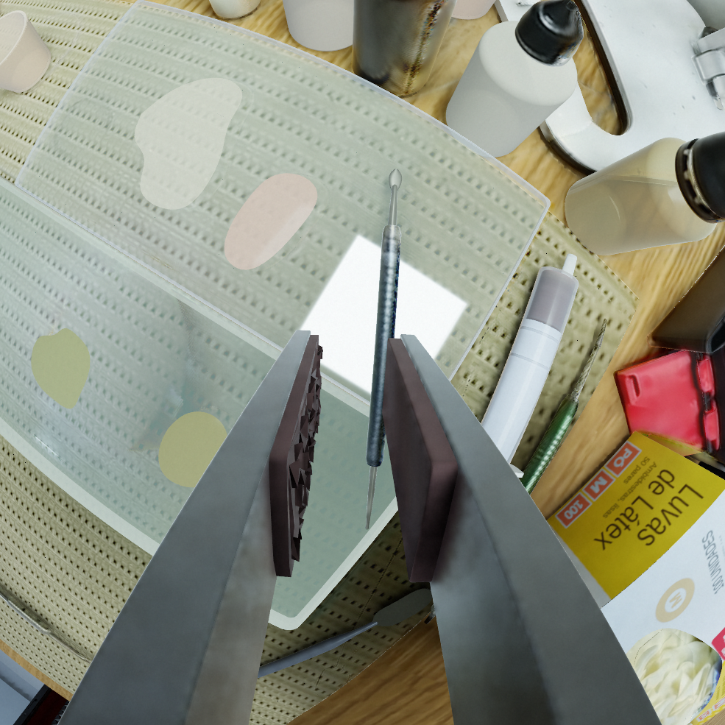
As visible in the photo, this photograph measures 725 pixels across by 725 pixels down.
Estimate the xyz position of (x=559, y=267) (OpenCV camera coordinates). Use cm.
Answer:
(7.2, -3.5, 13.6)

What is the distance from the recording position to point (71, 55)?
0.376 feet

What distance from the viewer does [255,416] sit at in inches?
1.98

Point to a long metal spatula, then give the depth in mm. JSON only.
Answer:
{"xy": [391, 615], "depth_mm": 145}

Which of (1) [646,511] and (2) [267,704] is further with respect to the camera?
(2) [267,704]

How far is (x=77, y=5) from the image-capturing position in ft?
0.362

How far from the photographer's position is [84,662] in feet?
0.489

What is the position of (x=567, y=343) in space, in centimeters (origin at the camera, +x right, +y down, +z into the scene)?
(7.6, -0.7, 13.9)

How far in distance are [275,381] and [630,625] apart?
150mm

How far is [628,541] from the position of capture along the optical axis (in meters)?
0.115

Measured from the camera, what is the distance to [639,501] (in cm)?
12.3

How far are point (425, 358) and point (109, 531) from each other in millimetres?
151

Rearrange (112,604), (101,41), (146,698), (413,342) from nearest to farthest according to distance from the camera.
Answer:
(146,698) → (413,342) → (101,41) → (112,604)

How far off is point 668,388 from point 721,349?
2.8cm

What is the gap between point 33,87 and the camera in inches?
4.53

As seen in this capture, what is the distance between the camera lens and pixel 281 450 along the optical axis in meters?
0.044

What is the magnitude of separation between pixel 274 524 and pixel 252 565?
0.035ft

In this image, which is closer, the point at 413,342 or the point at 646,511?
the point at 413,342
